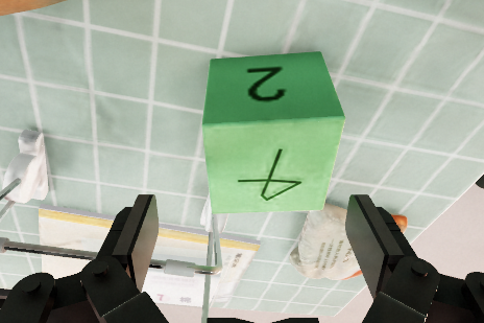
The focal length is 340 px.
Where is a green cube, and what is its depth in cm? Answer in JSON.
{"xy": [261, 164], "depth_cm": 17.9}
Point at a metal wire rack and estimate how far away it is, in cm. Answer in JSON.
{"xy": [26, 185], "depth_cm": 24.0}
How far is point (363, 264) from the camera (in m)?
0.135
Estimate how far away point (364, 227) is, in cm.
13.3
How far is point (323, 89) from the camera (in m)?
0.175
